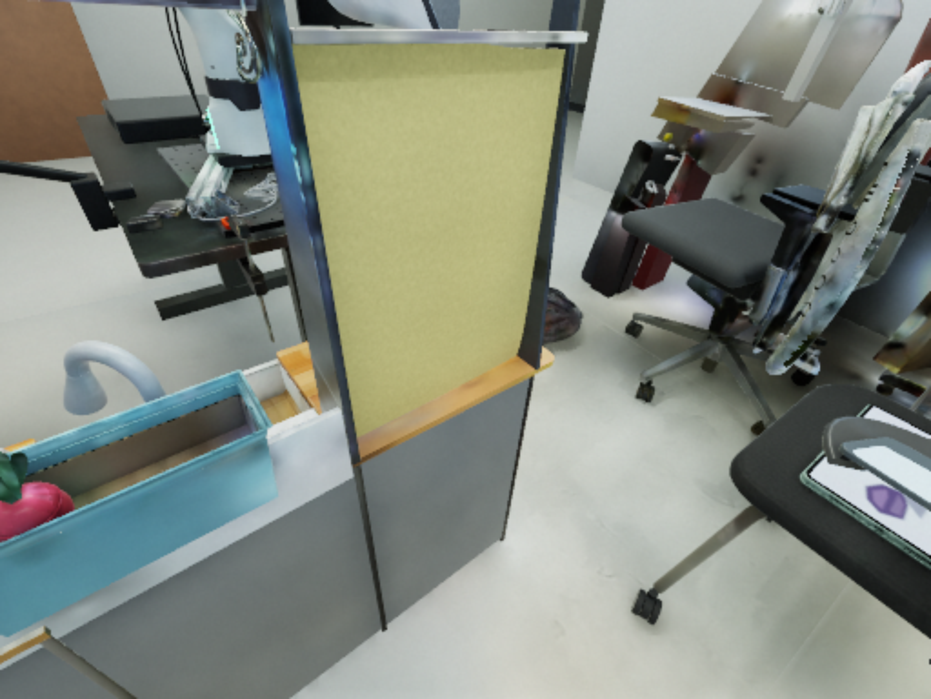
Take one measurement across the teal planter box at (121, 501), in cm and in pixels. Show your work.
Real span ≈ 14.5 cm
Opposite edges: (82, 426), (153, 562)
Span in pixels = √((153 - 82)² + (562 - 426)²) = 153 px
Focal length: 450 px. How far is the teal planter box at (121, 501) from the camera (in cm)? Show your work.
Distance from the camera = focal length × real span / span in pixels = 450 × 14.5 / 153 = 42.6 cm
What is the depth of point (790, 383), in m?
1.661
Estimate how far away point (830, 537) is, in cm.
64.3
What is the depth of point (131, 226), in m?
0.783
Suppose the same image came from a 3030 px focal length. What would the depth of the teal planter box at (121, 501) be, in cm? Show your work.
Distance from the camera = focal length × real span / span in pixels = 3030 × 14.5 / 153 = 287.2 cm
